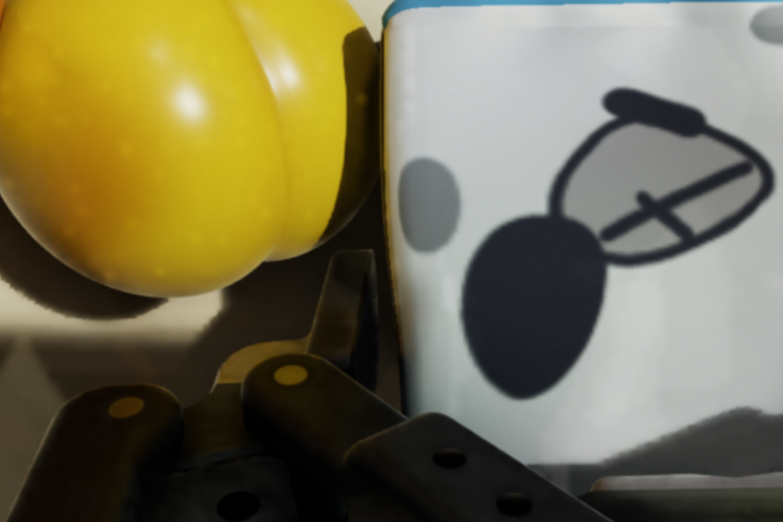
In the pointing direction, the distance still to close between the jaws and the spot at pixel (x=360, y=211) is 2.9 cm.
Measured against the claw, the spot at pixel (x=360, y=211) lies left.
